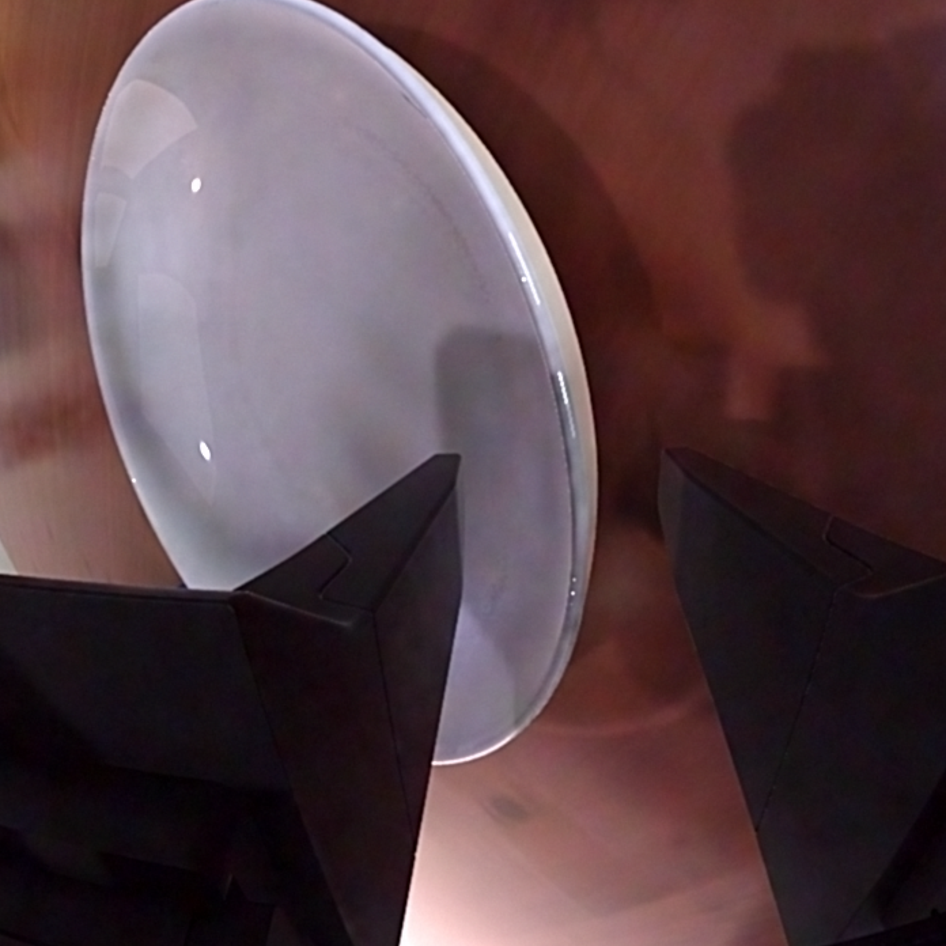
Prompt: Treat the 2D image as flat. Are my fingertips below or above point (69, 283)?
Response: In the 2D image, the fingertips are below point (69, 283).

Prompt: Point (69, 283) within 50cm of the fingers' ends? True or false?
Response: true

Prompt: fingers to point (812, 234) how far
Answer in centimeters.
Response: Around 5.6cm, I'd say.

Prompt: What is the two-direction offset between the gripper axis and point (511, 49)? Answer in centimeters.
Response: The gripper should go 0.7cm to the left and 6.8cm up.

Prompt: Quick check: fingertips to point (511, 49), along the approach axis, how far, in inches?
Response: Around 1.7in to go.

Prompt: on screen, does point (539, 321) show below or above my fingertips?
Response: Point (539, 321) appears above the fingertips in the picture.

